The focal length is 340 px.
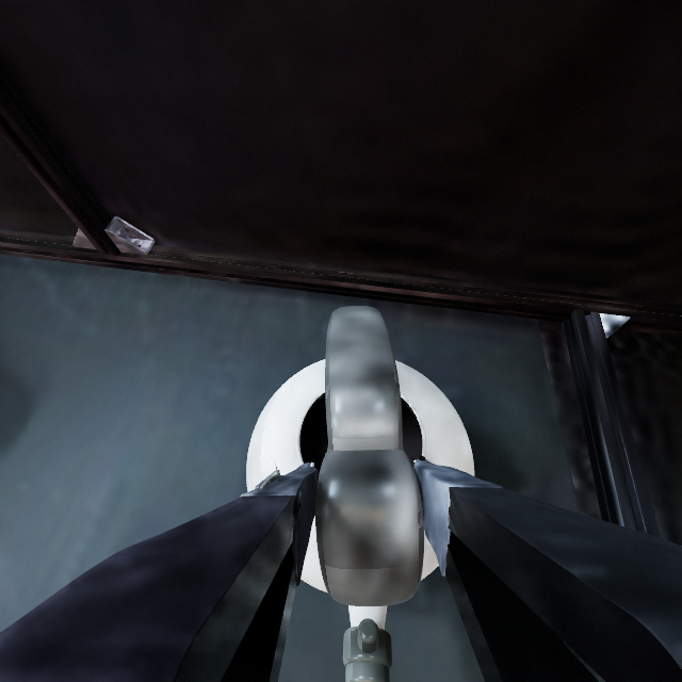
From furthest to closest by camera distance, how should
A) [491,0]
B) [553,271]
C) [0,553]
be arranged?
[553,271]
[0,553]
[491,0]

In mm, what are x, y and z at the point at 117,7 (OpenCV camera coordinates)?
(-120, -179, 184)

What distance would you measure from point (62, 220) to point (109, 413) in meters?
0.212

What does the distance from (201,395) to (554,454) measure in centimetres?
26.7

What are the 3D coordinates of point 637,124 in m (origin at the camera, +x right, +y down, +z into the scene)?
(0.165, -0.121, 0.191)

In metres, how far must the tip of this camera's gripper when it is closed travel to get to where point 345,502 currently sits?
0.017

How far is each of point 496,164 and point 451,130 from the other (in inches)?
1.51

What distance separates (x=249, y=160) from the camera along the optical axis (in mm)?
247

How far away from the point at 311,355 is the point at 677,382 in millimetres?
295

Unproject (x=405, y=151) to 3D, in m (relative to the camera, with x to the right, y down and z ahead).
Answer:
(0.042, -0.124, 0.224)

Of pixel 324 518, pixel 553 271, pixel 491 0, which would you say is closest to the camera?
pixel 324 518

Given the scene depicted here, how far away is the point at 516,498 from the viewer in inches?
2.69

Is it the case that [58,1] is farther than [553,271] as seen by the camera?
No

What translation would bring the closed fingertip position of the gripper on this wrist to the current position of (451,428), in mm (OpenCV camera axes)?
(44, 2, 53)

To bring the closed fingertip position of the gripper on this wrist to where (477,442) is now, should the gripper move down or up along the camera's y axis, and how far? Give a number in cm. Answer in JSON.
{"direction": "down", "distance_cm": 3.6}

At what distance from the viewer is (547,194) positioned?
23.3 centimetres

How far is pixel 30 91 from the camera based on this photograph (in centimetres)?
23.0

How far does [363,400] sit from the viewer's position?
9.7 cm

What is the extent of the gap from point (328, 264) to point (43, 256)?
0.956ft

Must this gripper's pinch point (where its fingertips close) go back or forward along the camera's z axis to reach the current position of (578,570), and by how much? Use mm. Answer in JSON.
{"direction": "back", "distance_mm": 63}

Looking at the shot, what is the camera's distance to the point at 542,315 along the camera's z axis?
30.1 cm

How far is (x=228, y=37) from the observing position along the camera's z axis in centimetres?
18.8

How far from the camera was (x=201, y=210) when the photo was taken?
294mm

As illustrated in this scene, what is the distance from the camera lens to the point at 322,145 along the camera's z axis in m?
0.230

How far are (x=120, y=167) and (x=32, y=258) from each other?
17.2 cm

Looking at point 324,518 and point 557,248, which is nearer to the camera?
point 324,518
